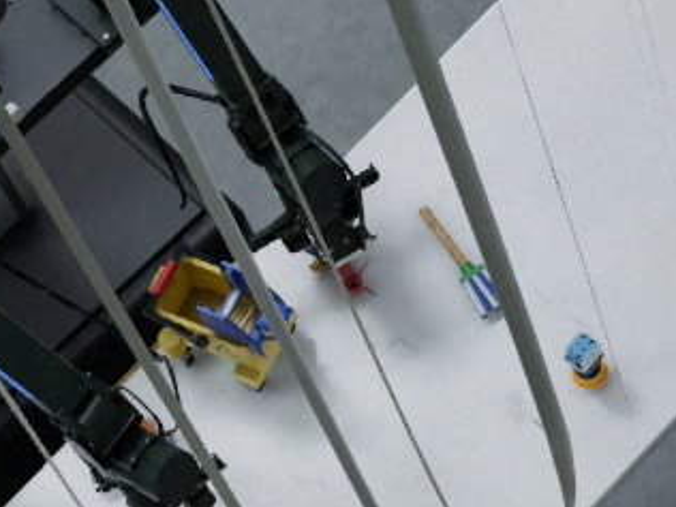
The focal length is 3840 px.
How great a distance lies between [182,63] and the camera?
5556mm

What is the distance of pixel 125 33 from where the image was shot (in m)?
2.94

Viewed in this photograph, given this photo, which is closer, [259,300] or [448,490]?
[259,300]

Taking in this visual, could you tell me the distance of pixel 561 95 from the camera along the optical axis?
4.55 meters

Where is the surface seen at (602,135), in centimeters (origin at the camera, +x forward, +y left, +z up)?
(452.0, -31.0, 13.8)

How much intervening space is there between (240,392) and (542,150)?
1.497 feet

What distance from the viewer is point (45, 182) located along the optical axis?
2985 millimetres

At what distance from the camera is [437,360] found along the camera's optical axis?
4436 millimetres

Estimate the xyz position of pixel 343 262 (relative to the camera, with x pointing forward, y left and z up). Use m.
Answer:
(4.386, -0.006, -0.010)

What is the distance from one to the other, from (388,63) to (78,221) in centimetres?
57.4

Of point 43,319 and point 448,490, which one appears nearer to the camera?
point 448,490

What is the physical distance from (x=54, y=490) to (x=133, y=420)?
0.28 metres

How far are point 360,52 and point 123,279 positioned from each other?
0.59 metres

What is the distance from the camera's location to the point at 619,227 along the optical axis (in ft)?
14.64

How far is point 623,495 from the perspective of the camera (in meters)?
5.13

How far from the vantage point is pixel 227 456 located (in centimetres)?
443.6

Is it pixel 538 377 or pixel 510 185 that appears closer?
pixel 538 377

